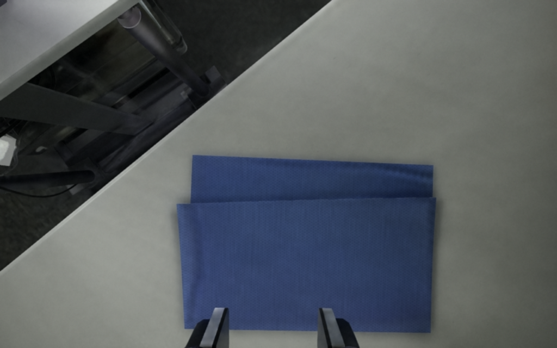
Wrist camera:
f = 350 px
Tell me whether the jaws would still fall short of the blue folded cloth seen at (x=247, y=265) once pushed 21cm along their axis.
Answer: no
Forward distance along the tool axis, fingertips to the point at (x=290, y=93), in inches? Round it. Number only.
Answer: 4
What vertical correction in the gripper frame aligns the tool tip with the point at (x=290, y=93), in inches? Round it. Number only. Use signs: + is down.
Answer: -5
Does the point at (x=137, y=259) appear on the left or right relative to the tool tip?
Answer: left
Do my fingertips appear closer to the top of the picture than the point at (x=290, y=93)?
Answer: no
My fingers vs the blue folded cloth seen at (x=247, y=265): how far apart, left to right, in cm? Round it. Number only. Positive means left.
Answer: +2
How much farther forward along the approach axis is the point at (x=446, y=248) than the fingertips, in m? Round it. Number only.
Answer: 0.11
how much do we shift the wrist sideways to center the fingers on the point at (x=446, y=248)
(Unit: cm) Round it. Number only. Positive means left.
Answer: -14
